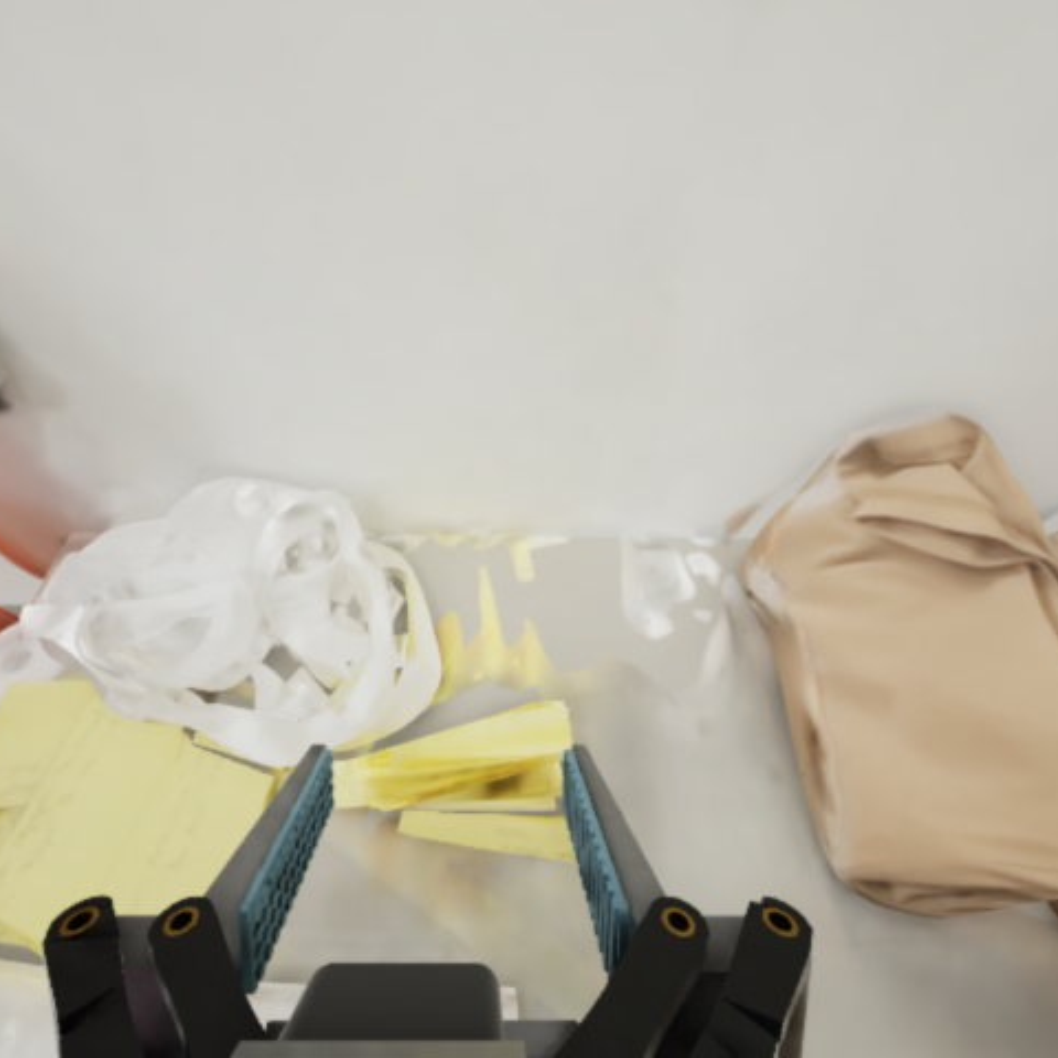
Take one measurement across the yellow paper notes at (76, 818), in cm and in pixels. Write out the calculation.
True size ≈ 5.9 cm
Edges: (35, 794), (125, 848)
Size in the image = √((125 − 35)² + (848 − 794)²) = 105 px
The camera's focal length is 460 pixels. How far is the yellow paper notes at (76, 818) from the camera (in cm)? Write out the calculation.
Depth = focal length × true size ÷ size in the image = 460 × 5.9 ÷ 105 = 25.8 cm
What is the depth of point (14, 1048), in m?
0.20
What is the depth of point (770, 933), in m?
0.09
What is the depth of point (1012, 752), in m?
0.20
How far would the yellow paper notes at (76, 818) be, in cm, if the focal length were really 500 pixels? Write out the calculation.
Depth = focal length × true size ÷ size in the image = 500 × 5.9 ÷ 105 = 28.1 cm
